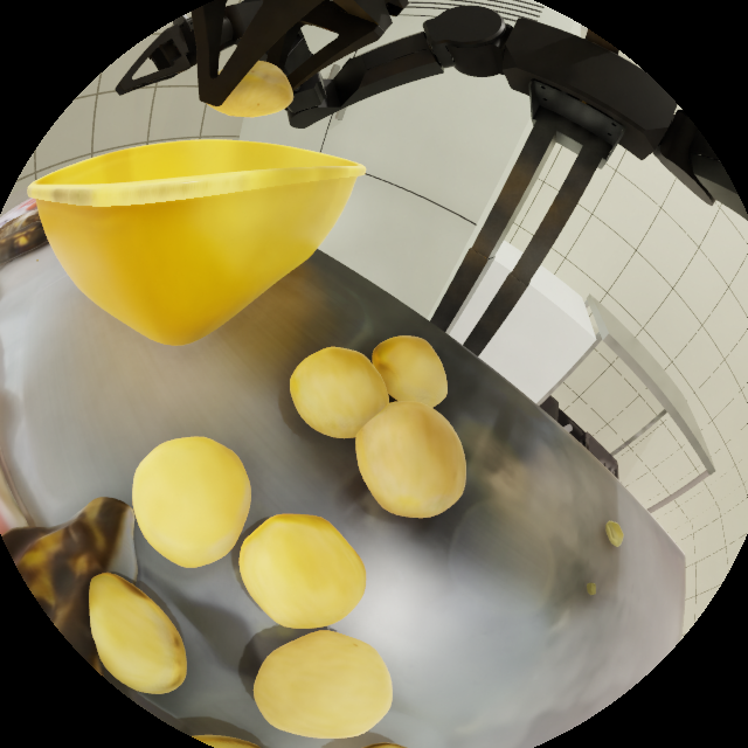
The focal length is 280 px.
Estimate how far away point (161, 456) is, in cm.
6.3
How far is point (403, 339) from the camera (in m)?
0.15
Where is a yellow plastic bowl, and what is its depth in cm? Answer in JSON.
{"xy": [188, 242], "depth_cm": 7.2}
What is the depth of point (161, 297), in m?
0.08
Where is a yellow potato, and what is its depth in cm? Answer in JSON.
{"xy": [407, 457], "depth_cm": 9.5}
